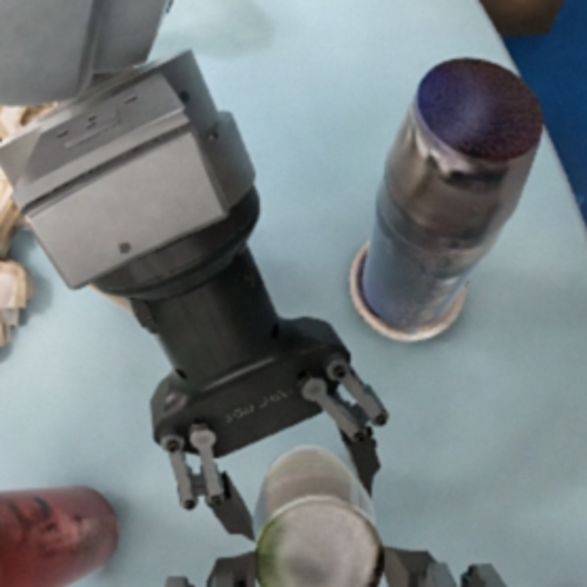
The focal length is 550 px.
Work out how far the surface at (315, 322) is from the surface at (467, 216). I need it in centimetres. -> Best guess: 8.1 centimetres.
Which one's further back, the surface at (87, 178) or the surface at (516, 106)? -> Farther: the surface at (516, 106)
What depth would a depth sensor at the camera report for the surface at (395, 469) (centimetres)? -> It's 38.1 centimetres away.
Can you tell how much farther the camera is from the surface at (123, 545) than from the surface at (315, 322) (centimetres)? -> 13.1 centimetres, approximately.
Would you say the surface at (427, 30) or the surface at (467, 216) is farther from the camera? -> The surface at (427, 30).
